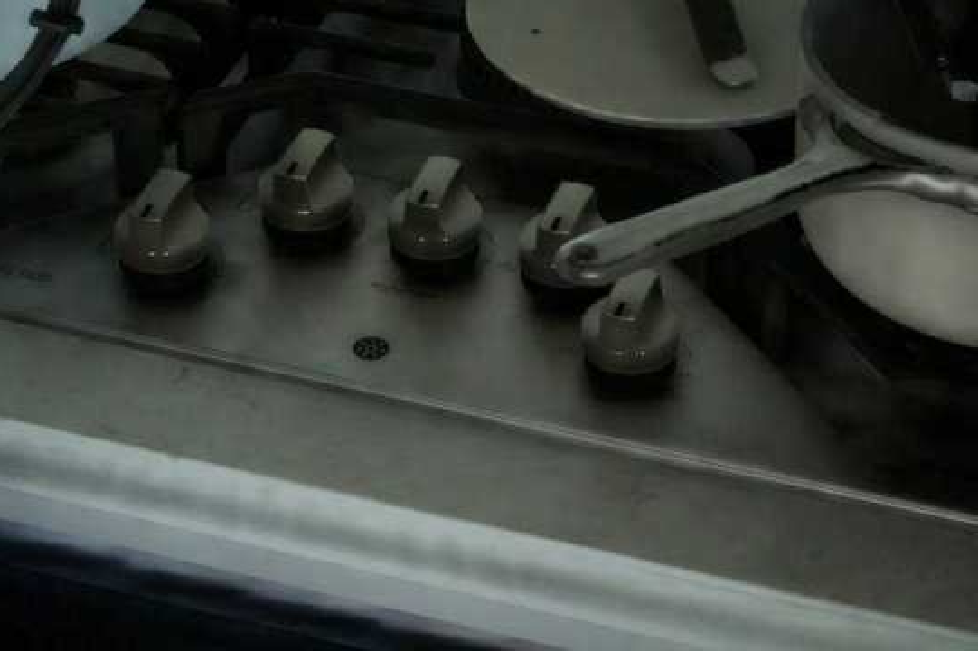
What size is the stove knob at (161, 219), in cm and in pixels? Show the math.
Real span ≈ 4.8 cm
Endpoints: (161, 168), (161, 273)
Span in the image = 273 − 168 = 105 px
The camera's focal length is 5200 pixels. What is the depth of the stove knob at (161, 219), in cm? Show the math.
Distance = focal length × real span ÷ span in the image = 5200 × 4.8 ÷ 105 = 237.7 cm
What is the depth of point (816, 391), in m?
2.283
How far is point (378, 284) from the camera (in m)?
2.305
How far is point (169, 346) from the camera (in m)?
2.279
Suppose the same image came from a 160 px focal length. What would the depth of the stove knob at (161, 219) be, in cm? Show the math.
Distance = focal length × real span ÷ span in the image = 160 × 4.8 ÷ 105 = 7.3 cm
